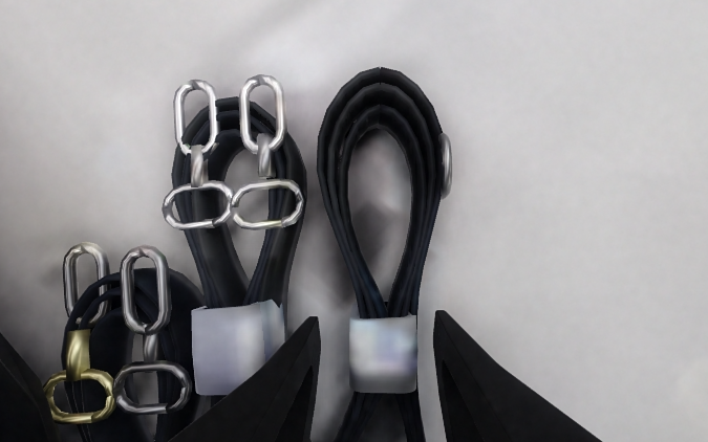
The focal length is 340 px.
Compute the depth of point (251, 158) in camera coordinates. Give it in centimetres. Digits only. 13.8
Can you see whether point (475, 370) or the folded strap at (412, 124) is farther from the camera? folded strap at (412, 124)
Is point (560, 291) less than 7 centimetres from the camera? no
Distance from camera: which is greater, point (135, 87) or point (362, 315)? point (135, 87)
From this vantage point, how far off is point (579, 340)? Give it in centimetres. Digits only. 12.8
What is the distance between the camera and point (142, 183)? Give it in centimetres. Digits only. 14.1
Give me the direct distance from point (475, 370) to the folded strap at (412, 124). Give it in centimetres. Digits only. 8.1
